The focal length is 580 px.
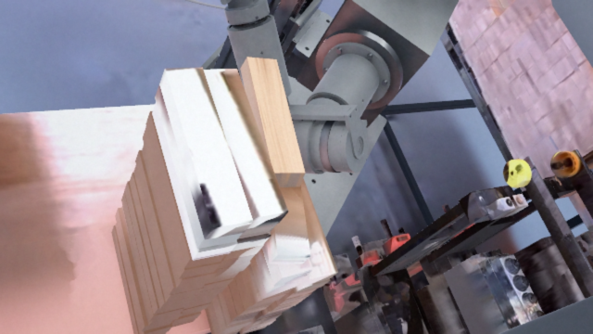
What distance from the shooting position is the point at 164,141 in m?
0.643

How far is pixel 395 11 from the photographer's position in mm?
1051

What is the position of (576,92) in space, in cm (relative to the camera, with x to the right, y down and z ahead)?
(62.3, -16.6, 129.2)

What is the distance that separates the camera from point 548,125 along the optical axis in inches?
53.65

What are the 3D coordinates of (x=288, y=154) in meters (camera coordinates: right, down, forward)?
(-0.010, -0.015, 0.707)

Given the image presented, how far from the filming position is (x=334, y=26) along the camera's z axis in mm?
1072

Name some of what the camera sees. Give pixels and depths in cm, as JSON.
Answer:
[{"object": "orange handwheel", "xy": [566, 163], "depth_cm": 108.0}]

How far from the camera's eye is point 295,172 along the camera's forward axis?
0.697 metres

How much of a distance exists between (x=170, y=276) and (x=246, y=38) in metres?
0.369

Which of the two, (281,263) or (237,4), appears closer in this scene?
(281,263)

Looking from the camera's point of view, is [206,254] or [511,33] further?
[511,33]

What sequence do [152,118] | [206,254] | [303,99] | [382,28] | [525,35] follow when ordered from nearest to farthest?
[206,254]
[152,118]
[382,28]
[525,35]
[303,99]

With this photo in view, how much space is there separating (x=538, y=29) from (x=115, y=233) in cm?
105.6

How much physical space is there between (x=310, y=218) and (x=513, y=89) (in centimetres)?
89.5

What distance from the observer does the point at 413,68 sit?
3.475 feet

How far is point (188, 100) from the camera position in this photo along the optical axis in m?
0.597

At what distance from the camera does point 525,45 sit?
4.586ft

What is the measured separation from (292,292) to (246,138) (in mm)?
243
